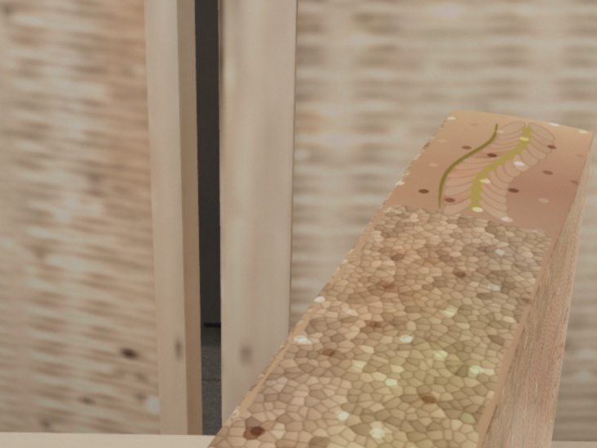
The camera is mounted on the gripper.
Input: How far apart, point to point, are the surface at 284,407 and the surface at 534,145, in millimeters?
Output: 116 mm
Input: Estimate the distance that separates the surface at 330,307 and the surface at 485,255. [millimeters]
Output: 34 mm
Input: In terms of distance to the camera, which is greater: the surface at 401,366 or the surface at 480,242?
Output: the surface at 480,242
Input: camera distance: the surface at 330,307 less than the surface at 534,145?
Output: yes
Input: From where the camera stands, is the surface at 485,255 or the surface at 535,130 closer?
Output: the surface at 485,255
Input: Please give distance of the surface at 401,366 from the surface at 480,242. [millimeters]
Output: 46 mm
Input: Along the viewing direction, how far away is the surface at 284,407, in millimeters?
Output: 157 mm
